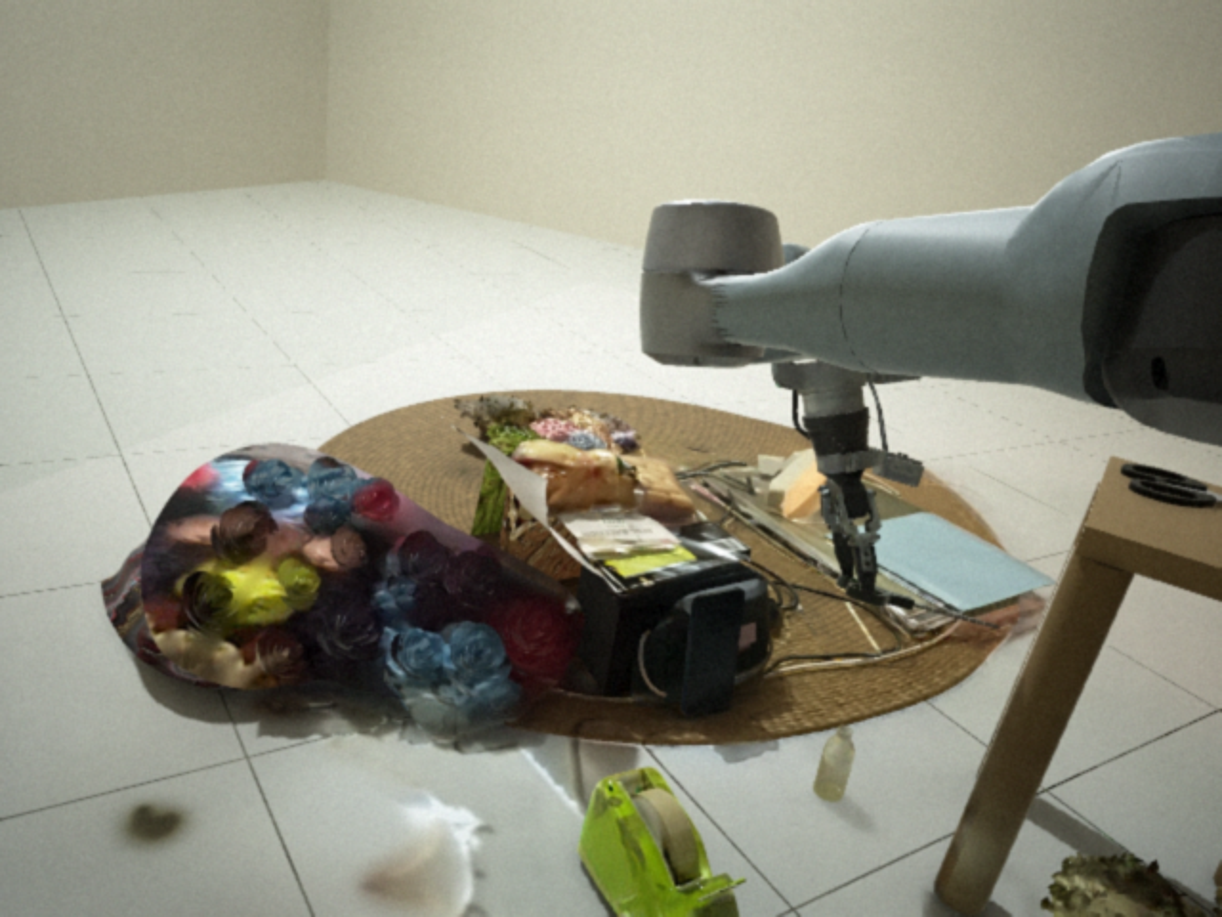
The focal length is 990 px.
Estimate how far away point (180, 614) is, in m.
1.21
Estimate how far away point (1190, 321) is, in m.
0.39
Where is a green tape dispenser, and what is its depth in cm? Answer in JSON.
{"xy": [648, 839], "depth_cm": 94.2}
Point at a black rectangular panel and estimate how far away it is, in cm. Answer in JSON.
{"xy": [716, 614], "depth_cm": 125.2}
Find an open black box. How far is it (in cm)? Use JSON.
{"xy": [627, 587], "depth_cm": 125.0}
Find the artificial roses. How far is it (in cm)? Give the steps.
Pixel: (459, 702)
Opposite edges: (389, 688), (509, 671)
Size in pixels = sqrt((509 - 389)^2 + (688 - 671)^2) = 121 px
Actual size ≈ 15.2 cm
Distance from the camera = focal length * actual size / size in pixels = 990 * 15.2 / 121 = 124.4 cm
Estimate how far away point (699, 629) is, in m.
1.24
